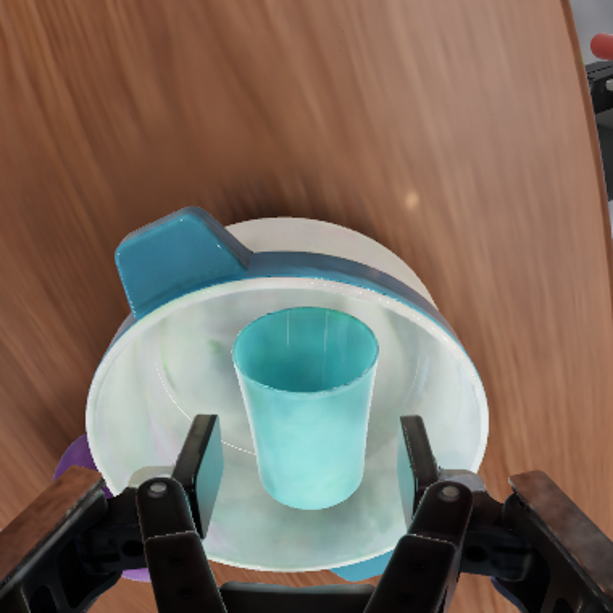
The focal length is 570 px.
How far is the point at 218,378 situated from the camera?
0.740 ft

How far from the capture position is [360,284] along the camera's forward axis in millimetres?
146

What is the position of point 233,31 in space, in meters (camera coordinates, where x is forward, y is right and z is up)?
(0.165, -0.024, 0.087)

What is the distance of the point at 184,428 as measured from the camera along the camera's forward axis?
234 millimetres

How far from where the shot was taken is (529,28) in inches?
6.53

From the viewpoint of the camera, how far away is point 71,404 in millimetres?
237

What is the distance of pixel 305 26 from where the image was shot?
16.5 centimetres

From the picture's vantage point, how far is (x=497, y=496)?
27.5 cm

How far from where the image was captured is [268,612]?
0.099 metres

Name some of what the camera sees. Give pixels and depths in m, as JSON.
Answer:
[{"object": "turquoise cup", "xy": [284, 365], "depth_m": 0.219}]

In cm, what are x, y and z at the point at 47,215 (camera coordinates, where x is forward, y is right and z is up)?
(19.4, -9.6, 3.1)

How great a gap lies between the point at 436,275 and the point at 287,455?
8.5 cm

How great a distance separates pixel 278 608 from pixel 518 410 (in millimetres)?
178
